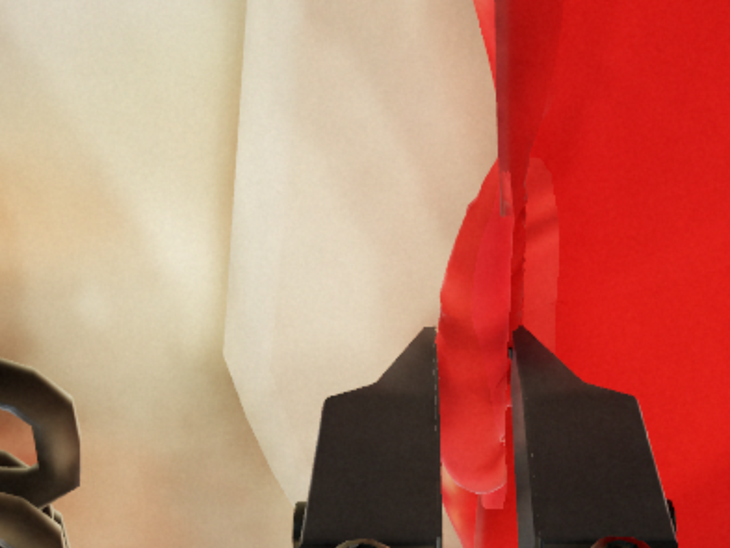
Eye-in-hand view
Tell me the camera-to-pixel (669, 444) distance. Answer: 18.0 cm
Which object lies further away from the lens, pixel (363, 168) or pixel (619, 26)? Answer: Pixel (363, 168)
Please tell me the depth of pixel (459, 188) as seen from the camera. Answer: 17.7 cm
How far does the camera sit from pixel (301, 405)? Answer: 19.5 cm
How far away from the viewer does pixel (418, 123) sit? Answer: 16.9 cm
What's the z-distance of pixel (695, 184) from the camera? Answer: 15.6 cm
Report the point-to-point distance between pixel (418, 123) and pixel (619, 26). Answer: 4.4 cm
